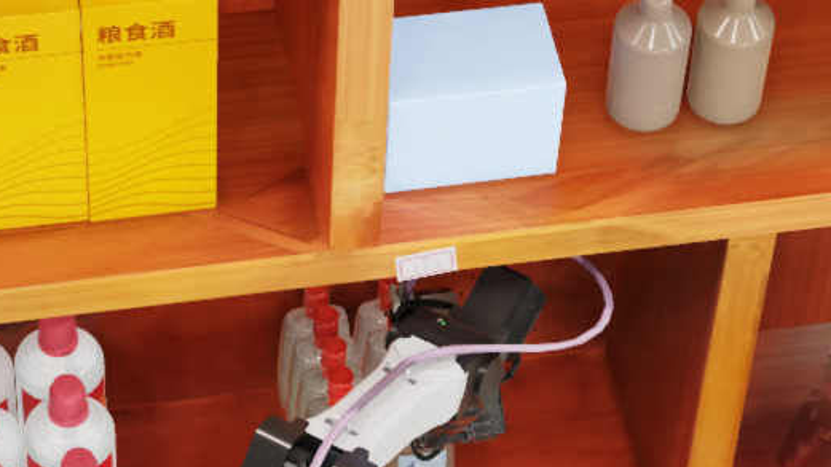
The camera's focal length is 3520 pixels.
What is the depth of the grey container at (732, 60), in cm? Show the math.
Actual size ≈ 5.8 cm
Endpoints: (692, 55), (766, 65)
Size in pixels = sqrt((766 - 692)^2 + (65 - 55)^2) = 75 px
Depth = focal length * actual size / size in pixels = 3520 * 5.8 / 75 = 272.2 cm
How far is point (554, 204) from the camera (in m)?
2.691
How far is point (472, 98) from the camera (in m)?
2.623
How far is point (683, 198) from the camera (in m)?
2.701
